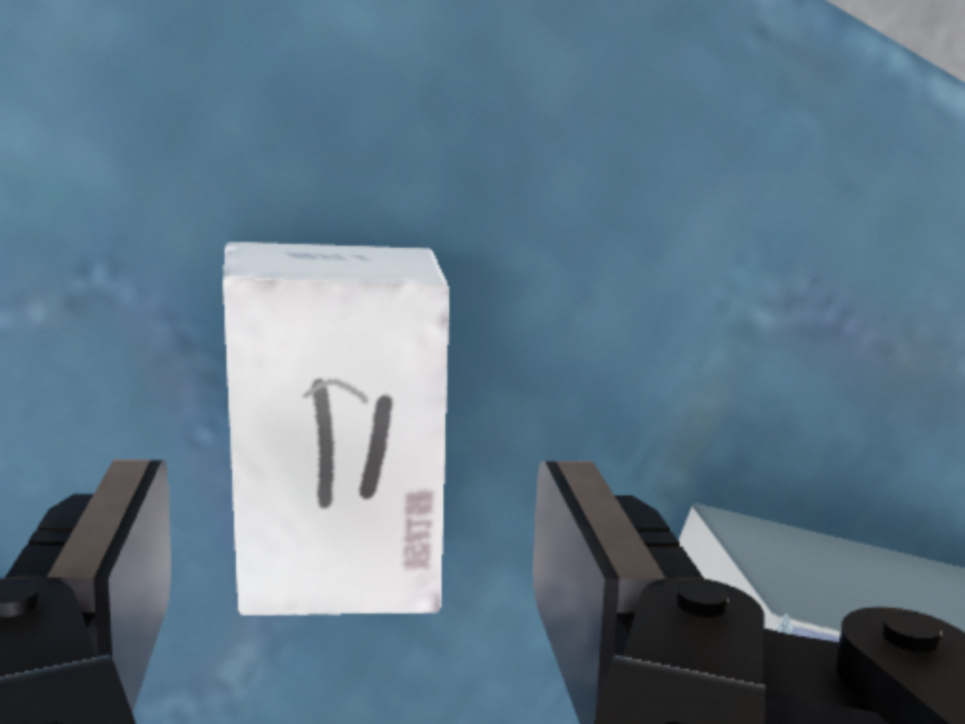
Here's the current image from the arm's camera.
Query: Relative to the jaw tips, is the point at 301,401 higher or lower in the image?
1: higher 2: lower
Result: 1
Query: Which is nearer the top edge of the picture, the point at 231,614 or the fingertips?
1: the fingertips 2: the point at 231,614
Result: 1
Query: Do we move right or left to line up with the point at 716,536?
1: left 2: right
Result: 2
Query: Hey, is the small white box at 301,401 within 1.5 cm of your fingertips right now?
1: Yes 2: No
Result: 2
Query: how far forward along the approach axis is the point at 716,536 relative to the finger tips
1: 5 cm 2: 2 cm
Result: 1
